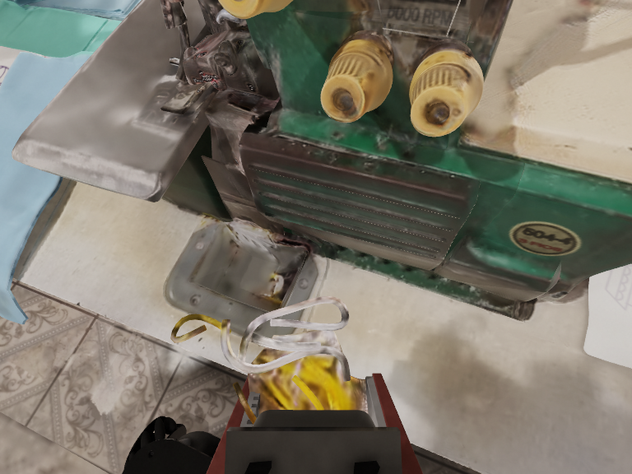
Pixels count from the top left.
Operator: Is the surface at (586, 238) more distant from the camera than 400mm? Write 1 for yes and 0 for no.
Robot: 0
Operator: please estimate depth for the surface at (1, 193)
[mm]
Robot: Depth: 294mm.
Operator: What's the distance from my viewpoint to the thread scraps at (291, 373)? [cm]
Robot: I'd say 13.3cm.
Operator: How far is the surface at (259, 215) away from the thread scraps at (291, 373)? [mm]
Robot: The distance is about 152mm.
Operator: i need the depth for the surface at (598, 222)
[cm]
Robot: Roughly 15.3cm.
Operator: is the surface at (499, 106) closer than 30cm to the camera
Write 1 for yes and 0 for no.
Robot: 1
